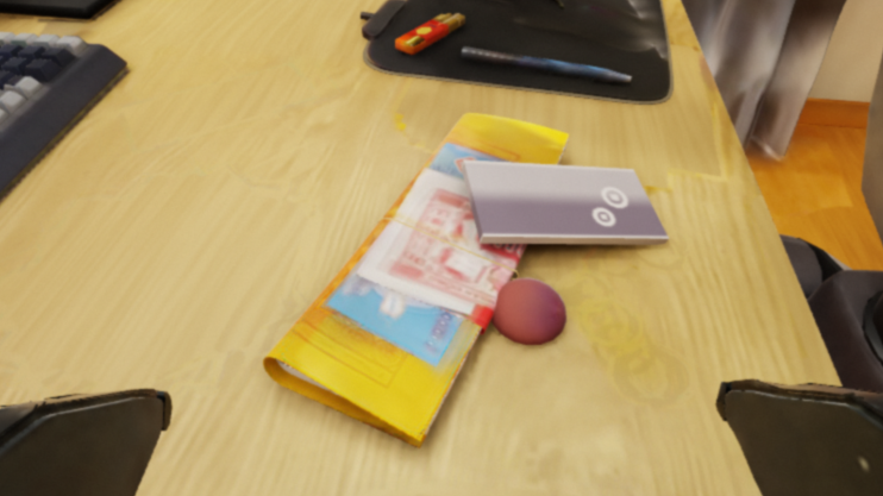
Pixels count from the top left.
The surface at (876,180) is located 32.5 centimetres from the end effector's fingertips.
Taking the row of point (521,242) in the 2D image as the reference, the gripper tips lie below it.
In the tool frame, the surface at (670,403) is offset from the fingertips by 10.5 centimetres right, 9.4 centimetres down and 17.1 centimetres forward.
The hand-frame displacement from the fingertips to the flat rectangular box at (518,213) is 4.5 centimetres right, 2.1 centimetres down and 24.2 centimetres forward.
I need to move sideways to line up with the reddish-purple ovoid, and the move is 4.7 centimetres right.
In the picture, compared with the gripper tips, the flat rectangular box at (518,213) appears higher.
